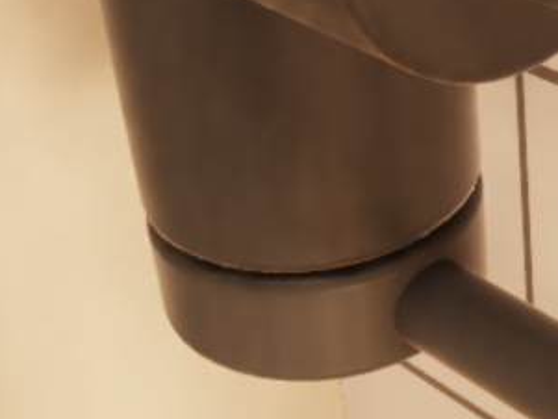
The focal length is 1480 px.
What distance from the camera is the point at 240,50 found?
0.104 m

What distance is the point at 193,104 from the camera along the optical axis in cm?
10.8

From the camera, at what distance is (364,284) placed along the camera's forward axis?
115 mm

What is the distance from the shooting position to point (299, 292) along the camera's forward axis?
4.53 inches

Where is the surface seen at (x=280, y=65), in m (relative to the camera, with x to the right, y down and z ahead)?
(0.000, -0.010, 0.104)

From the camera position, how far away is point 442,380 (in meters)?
0.177

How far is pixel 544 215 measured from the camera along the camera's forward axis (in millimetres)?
147

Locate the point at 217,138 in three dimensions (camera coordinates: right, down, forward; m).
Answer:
(-0.004, -0.005, 0.109)

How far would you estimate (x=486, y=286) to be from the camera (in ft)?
0.375

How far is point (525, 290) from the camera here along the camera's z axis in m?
0.155

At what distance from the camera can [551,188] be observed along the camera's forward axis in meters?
0.144

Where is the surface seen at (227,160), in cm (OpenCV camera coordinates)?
(-0.4, -0.4, 11.0)

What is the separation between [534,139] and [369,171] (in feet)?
0.124

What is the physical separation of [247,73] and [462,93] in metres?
0.019
